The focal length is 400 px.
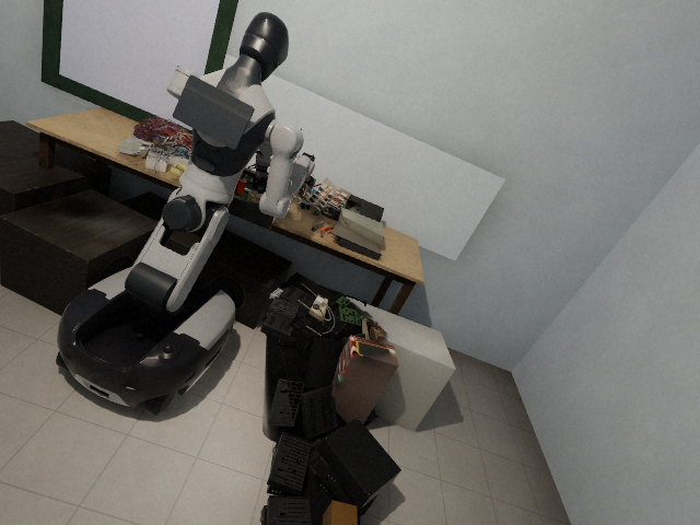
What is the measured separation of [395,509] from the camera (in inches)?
73.98

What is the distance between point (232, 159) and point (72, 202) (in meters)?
1.14

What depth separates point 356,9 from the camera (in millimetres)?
2204

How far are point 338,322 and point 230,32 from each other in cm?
174.5

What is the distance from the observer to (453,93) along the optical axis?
235.8 cm

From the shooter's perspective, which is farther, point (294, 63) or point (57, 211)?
point (294, 63)

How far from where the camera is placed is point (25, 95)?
2.56 meters

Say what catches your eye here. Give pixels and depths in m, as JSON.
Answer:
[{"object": "tangled cables", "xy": [178, 137], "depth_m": 2.353}]

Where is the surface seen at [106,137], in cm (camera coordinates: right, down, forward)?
(-133.6, -68.8, 221.5)

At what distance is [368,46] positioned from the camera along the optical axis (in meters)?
2.28

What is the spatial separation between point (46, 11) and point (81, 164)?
2.918 ft

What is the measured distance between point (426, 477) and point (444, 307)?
4.140ft

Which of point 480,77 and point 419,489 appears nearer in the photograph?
point 419,489

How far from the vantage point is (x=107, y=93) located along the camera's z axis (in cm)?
250.7

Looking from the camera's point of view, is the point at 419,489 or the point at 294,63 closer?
the point at 419,489

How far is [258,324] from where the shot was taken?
2.56 metres

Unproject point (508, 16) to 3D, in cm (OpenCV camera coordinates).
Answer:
(84.9, -131.9, 216.6)

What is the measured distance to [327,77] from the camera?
2.37 meters
